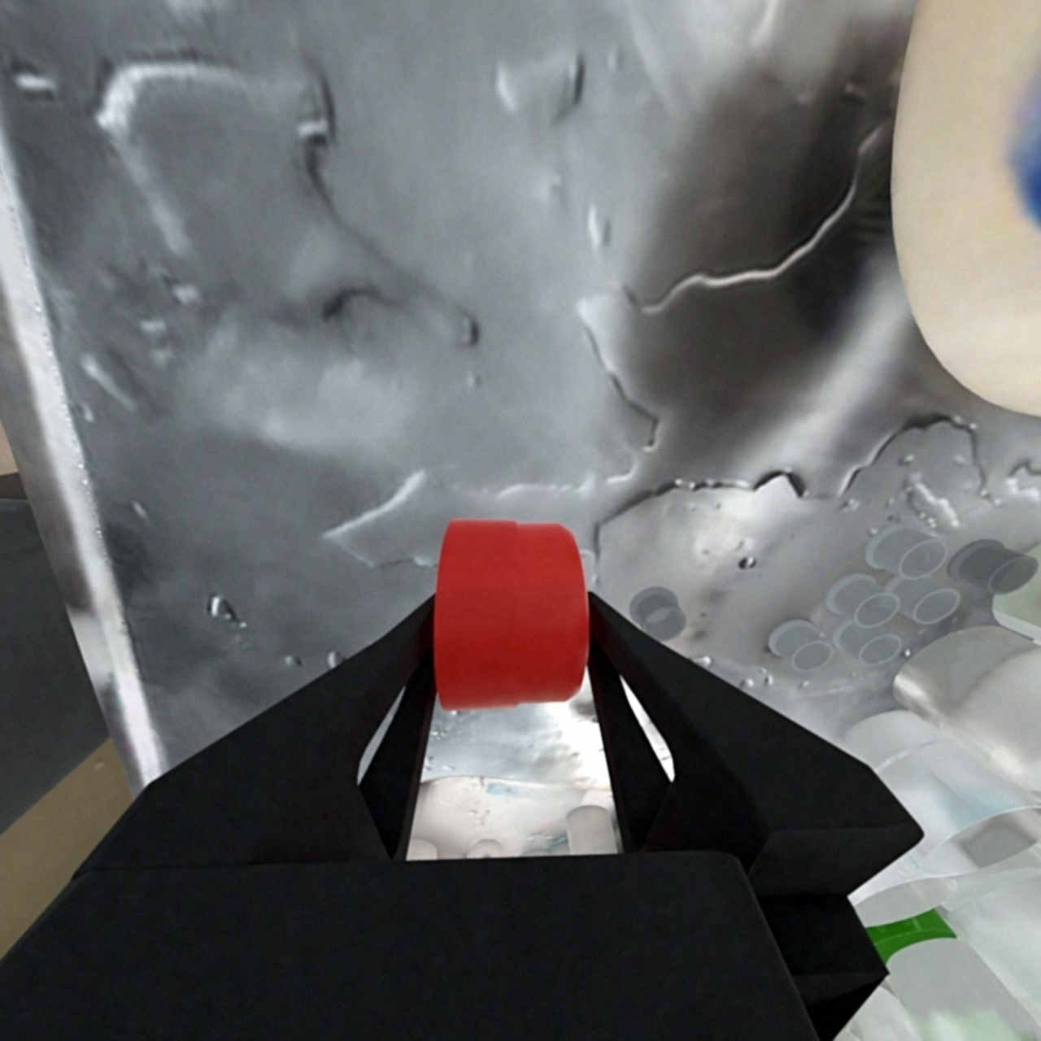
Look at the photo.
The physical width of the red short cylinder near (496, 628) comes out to 40 mm.
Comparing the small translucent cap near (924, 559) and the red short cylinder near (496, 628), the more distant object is the small translucent cap.
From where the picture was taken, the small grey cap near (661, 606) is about 141 mm away.
